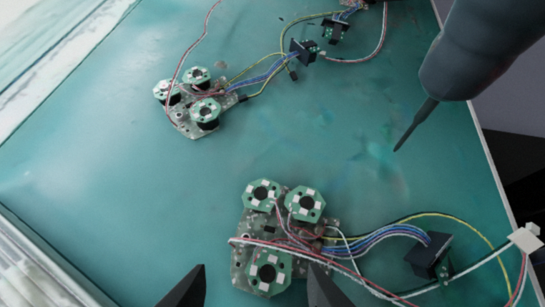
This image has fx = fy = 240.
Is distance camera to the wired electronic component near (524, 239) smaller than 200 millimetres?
Yes

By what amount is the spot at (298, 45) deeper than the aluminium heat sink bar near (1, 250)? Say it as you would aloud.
Sixty-five millimetres

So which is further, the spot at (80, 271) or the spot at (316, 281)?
The spot at (80, 271)

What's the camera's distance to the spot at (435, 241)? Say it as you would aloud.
One hundred twelve millimetres

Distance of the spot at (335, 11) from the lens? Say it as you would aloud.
Two hundred forty-one millimetres

